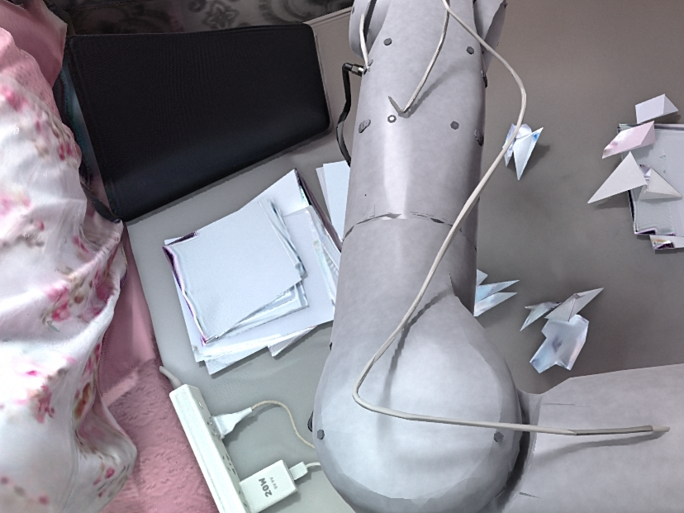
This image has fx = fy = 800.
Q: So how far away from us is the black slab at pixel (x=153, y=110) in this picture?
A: 103.5 cm
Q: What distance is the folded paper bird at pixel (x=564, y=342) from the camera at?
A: 89.8 cm
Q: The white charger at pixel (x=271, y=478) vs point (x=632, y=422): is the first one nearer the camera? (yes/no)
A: No
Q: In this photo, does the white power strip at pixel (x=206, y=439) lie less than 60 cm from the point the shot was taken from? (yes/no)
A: No
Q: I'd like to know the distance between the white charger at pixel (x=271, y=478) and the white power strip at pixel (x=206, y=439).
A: 8.2 cm
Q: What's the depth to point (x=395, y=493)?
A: 35.5 cm
